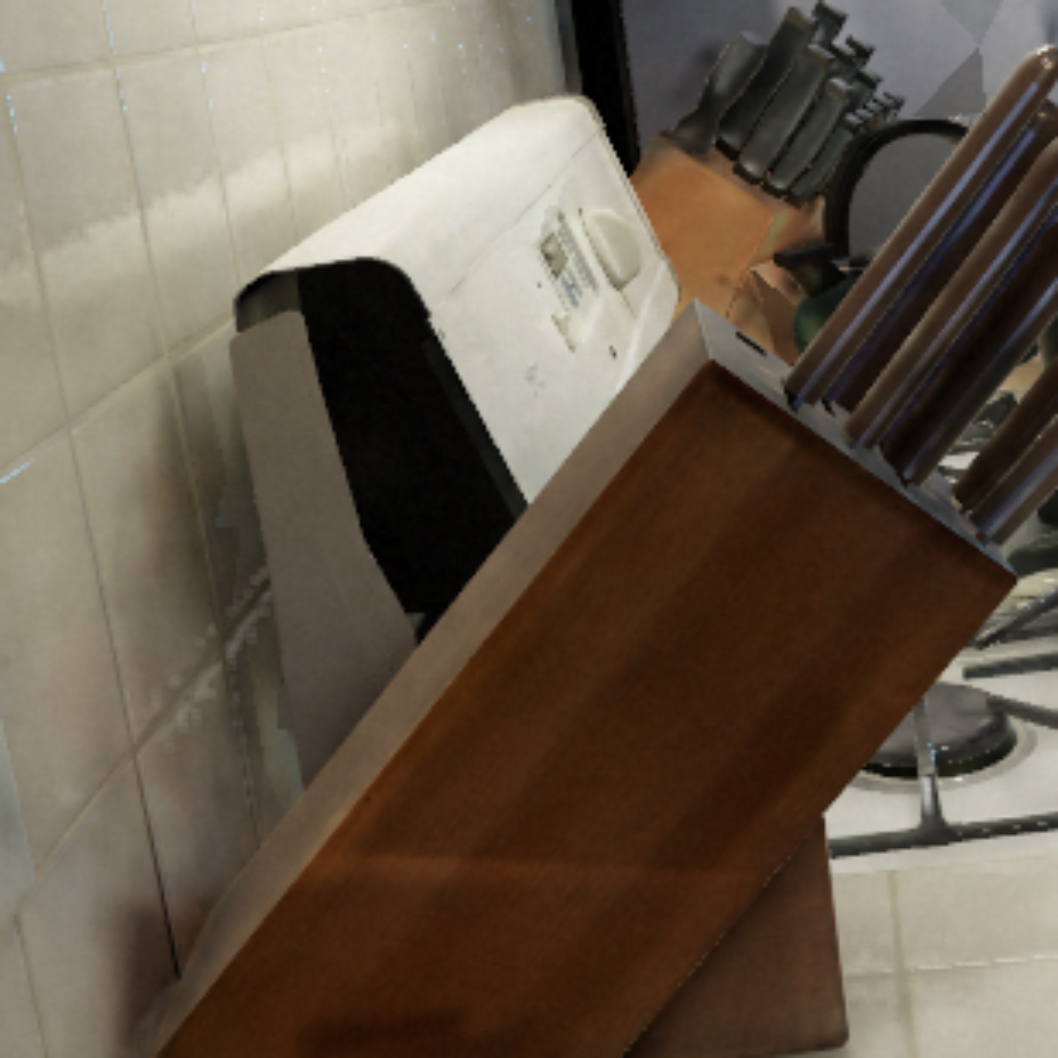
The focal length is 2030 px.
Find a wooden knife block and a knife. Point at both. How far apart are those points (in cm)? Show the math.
Wooden knife block: at (604, 813), depth ≈ 61.4 cm
Knife: at (878, 405), depth ≈ 60.7 cm
Offset in the image plane ≈ 14.8 cm
Depth offset = 61.4 − 60.7 = 0.7 cm
Total distance = √(offset in the image plane² + depth offset²) = √(14.8² + 0.7²) = 14.8 cm
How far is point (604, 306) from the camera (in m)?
1.135
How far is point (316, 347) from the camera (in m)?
0.803
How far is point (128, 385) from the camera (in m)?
0.715
